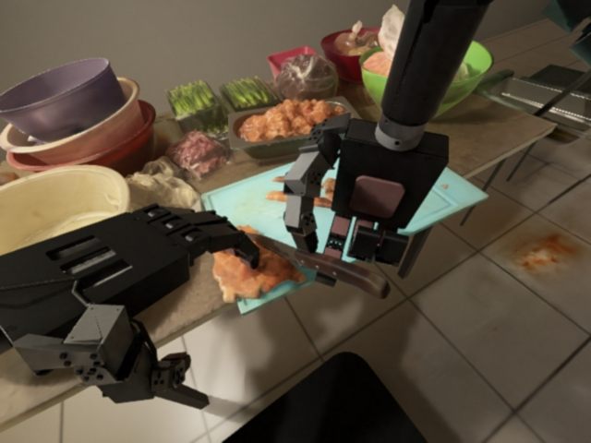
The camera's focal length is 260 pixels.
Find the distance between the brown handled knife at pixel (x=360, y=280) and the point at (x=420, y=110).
Approximately 15.8 cm.
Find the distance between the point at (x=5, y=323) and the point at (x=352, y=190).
Approximately 32.8 cm.
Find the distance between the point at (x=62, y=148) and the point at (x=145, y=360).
Approximately 54.2 cm.
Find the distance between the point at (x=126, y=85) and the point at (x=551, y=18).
Approximately 81.0 cm.
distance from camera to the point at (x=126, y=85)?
That's 66.6 cm.
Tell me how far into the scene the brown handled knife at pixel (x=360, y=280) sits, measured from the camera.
24.7 cm from the camera.
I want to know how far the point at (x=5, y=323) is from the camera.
Close to 17.4 cm.
